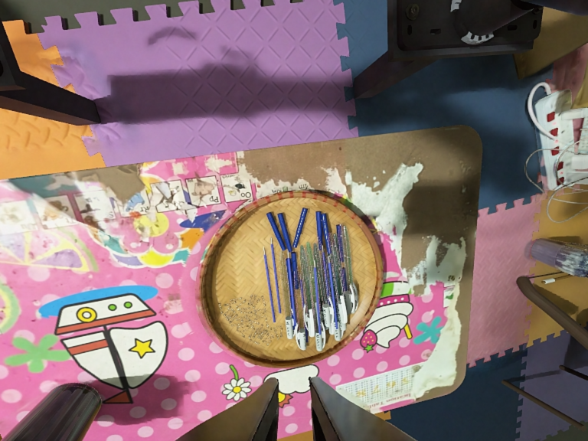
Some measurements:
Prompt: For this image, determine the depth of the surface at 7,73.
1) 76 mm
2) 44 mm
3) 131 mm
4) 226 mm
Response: 4) 226 mm

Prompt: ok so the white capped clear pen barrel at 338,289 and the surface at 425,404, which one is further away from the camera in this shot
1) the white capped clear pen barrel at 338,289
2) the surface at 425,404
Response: 2) the surface at 425,404

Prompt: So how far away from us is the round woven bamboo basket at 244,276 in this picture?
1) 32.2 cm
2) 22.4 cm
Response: 1) 32.2 cm

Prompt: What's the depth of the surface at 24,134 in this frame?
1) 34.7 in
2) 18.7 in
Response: 2) 18.7 in

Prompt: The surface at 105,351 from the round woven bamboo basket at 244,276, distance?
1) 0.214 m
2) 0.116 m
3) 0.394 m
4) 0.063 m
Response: 1) 0.214 m

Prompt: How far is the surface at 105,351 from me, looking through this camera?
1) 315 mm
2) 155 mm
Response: 1) 315 mm

